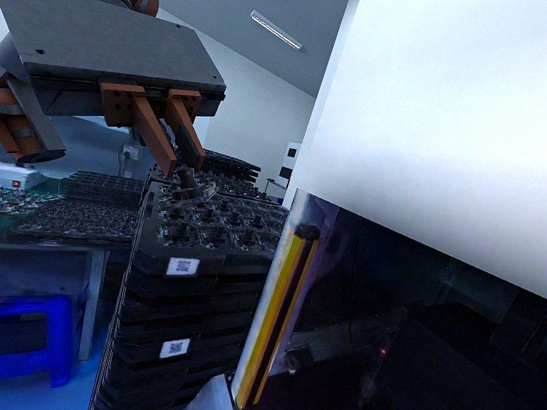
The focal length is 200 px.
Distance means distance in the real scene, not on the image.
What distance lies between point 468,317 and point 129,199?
57.85 inches

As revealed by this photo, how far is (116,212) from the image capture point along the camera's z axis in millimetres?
1103

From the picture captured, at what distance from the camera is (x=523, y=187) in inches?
3.83

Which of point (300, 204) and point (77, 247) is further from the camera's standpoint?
point (77, 247)

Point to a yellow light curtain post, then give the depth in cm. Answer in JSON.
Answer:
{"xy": [287, 300], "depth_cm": 25.2}

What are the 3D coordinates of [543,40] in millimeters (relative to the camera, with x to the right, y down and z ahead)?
(131, -80, 99)

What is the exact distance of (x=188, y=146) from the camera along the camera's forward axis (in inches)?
6.87

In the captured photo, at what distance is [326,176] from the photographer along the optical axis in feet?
0.68

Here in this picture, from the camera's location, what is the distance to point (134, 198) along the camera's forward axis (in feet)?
4.01

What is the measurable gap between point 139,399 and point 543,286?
40.5 cm

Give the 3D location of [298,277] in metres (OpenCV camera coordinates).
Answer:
(0.029, 0.088, 0.245)

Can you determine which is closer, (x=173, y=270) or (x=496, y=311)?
(x=173, y=270)

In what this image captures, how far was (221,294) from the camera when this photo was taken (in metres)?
0.28

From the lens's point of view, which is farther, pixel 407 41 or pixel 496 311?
pixel 496 311

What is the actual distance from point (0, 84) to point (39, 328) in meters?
1.08

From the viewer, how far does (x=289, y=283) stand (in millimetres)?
237

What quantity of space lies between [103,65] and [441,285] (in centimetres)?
85.6

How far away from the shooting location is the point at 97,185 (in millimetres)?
1172
